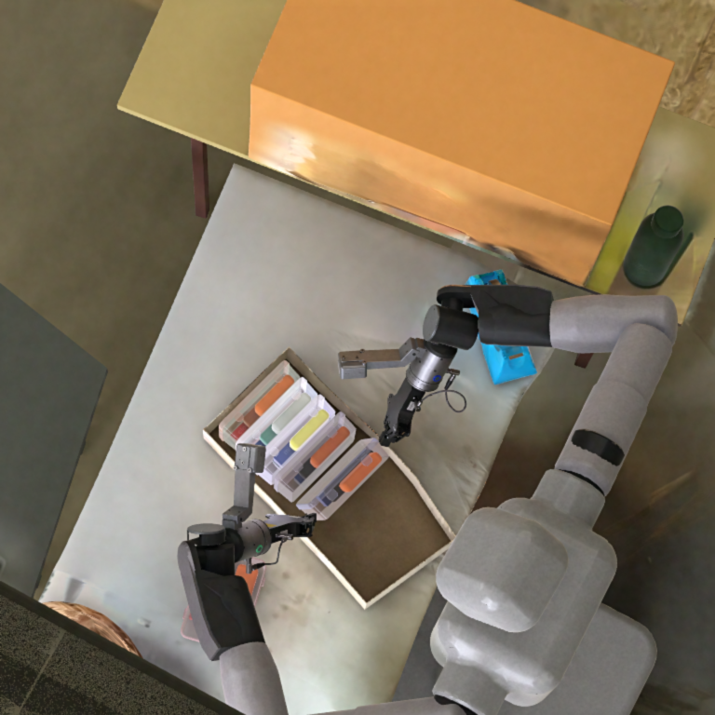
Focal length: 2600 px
* **Euclidean the green flask near (639, 266)–the packed clear tub near (349, 476) (meters):** 0.6
* **the green flask near (639, 266) depth estimate (meters):** 4.4
* **the packed clear tub near (349, 476) depth value (meters):** 4.3
* **the big carton near (475, 99) distance from viewpoint (meters):** 4.2
* **distance from camera to point (156, 501) (meters):** 4.4
* **distance between point (523, 85) and point (394, 534) (meters):** 0.8
